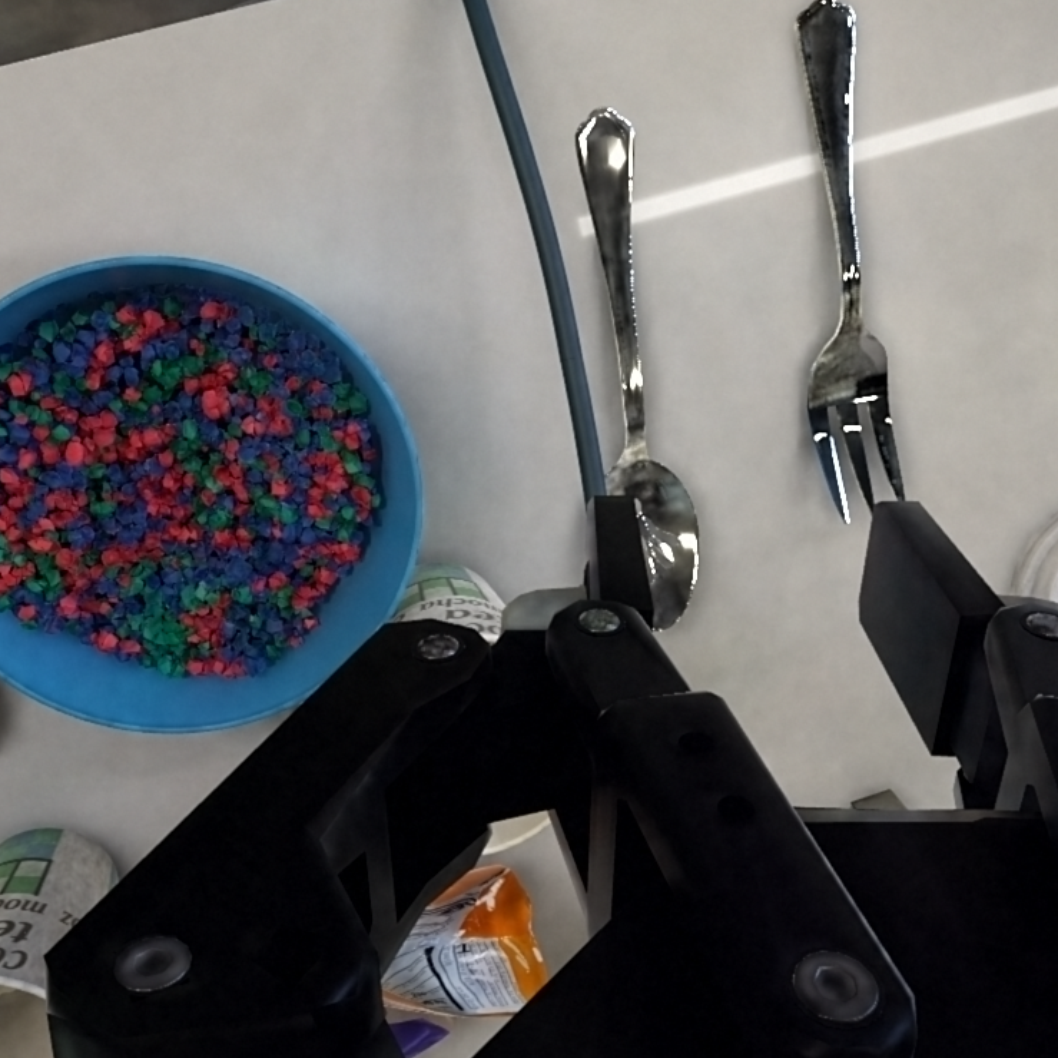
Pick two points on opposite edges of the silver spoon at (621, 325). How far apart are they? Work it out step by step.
Actual size ≈ 21.6 cm
Edges: (588, 117), (671, 625)
Apparent size = sqrt((671 - 588)^2 + (625 - 117)^2) = 515 px
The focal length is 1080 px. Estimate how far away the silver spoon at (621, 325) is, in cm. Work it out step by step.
Distance from the camera = focal length * actual size / apparent size = 1080 * 21.6 / 515 = 45.3 cm
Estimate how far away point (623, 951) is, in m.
0.084
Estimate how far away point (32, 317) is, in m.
0.368
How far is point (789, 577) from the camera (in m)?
0.515
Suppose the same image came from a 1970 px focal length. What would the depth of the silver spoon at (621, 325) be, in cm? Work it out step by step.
Distance from the camera = focal length * actual size / apparent size = 1970 * 21.6 / 515 = 82.6 cm
